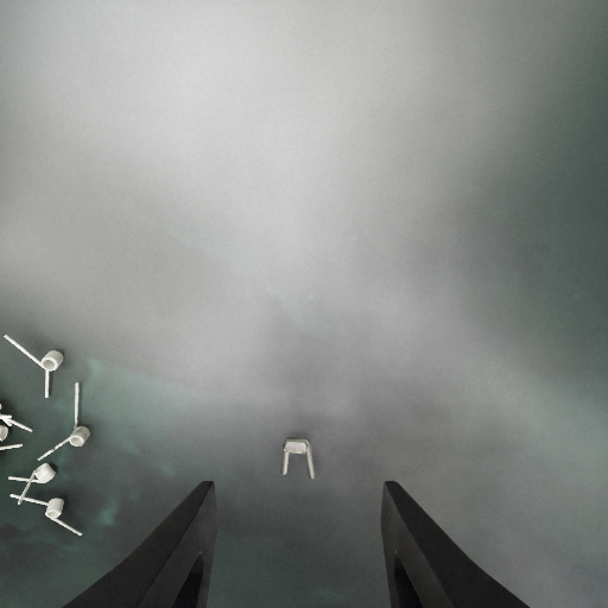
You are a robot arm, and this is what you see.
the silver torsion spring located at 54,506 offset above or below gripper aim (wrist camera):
down: 1.2 inches
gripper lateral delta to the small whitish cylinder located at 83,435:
left: 2.7 inches
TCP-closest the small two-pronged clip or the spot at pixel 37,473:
the small two-pronged clip
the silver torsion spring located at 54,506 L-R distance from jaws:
left: 3.2 inches
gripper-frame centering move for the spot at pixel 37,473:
left: 3.3 inches and down: 0.7 inches
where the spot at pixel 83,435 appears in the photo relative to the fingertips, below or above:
above
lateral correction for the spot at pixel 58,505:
left
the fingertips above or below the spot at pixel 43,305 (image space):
below
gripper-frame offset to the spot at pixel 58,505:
left: 3.2 inches, down: 1.2 inches and forward: 1.2 inches
